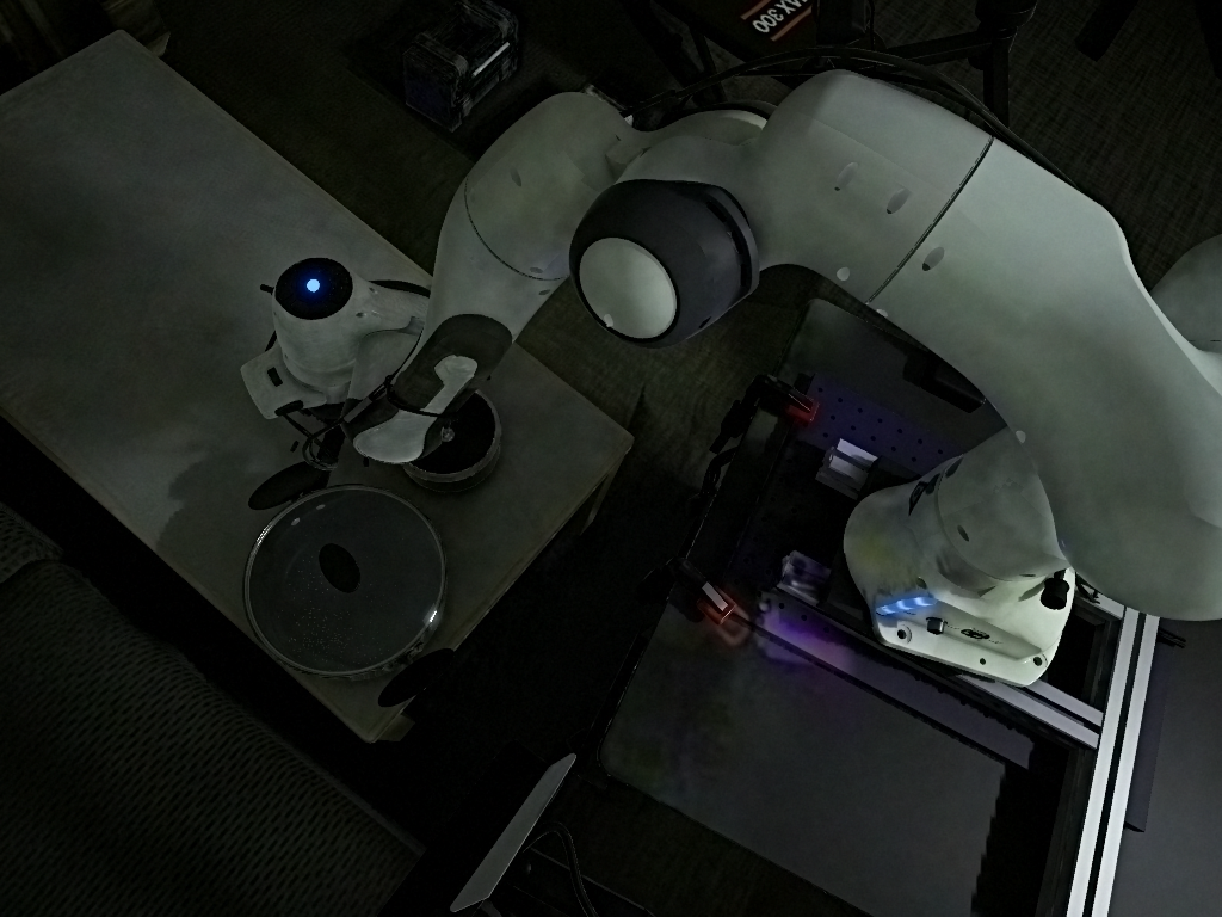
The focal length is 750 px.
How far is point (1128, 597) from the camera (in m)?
0.39
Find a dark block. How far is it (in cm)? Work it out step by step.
Location: (426, 68)
Opposite edges: (411, 107), (507, 10)
Apparent size = sqrt((507 - 411)**2 + (107 - 10)**2) = 136 px
Actual size ~ 32.7 cm
Depth = focal length * actual size / apparent size = 750 * 32.7 / 136 = 180.3 cm
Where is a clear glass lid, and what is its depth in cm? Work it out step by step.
Location: (310, 602)
Opposite edges: (277, 513), (411, 648)
Apparent size = sqrt((411 - 277)**2 + (648 - 513)**2) = 190 px
Actual size ~ 23.1 cm
Depth = focal length * actual size / apparent size = 750 * 23.1 / 190 = 91.2 cm
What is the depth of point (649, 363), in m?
1.71
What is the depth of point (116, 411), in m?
1.03
